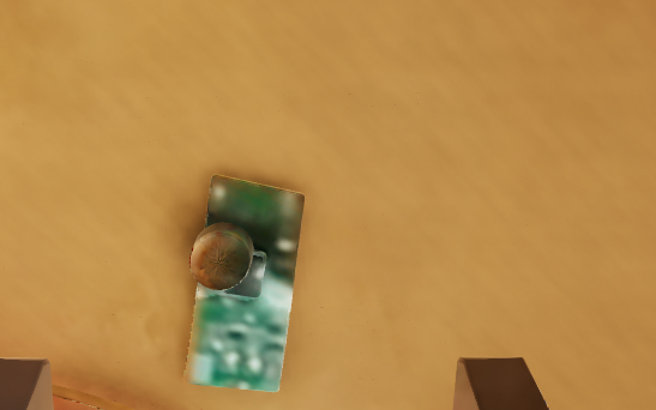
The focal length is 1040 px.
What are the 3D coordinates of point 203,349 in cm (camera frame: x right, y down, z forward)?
(-2.7, 3.1, 22.4)

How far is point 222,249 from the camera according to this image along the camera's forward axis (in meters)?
0.21

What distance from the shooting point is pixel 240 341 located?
224 mm

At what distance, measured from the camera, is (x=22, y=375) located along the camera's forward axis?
128 millimetres

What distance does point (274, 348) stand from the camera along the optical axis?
0.23m

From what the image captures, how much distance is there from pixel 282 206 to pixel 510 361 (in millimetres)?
90

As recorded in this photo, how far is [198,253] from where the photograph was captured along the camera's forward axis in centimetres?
20.9

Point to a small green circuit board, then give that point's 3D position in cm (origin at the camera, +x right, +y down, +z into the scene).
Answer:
(253, 284), at (-1.6, 1.7, 21.8)

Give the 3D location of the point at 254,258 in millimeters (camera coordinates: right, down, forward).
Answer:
(-15, 11, 216)

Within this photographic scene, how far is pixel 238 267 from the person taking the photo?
210mm

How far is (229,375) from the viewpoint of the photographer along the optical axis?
226mm

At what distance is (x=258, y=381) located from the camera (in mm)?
227
